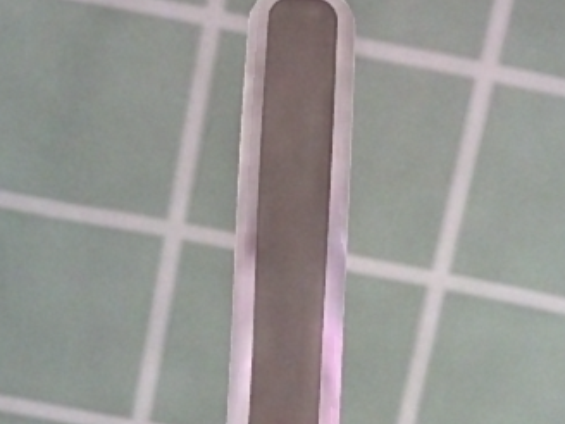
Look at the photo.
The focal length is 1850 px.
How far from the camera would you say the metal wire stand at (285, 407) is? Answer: 0.205m
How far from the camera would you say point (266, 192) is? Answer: 0.219m
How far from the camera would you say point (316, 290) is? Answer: 0.213m
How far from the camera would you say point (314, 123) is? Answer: 0.224m
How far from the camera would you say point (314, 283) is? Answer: 0.213m
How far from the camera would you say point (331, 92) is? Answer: 0.226m
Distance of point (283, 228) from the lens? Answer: 0.217m
